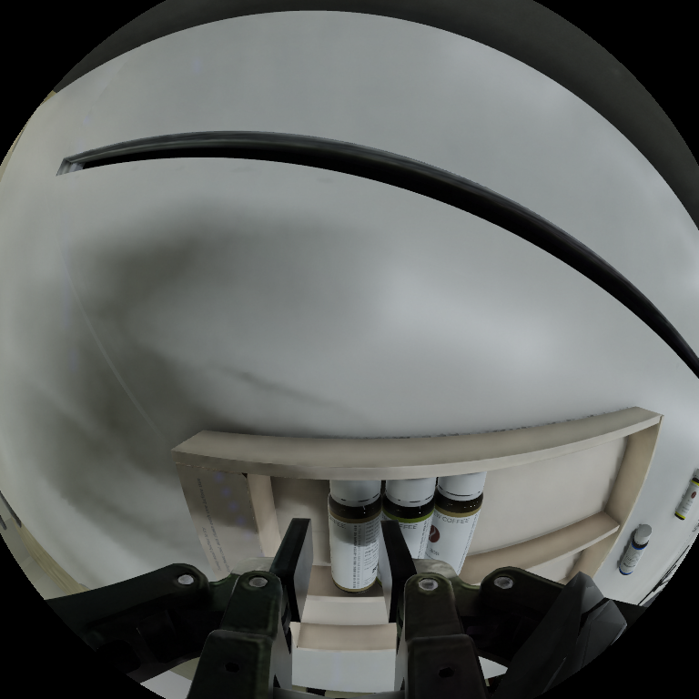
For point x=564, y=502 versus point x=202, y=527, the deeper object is point x=564, y=502.
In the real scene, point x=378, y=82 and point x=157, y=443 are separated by 24.0 centimetres, point to point.
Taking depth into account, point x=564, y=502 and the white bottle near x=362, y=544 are 14.2 centimetres apart.
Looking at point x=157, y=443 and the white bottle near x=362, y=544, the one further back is point x=157, y=443.
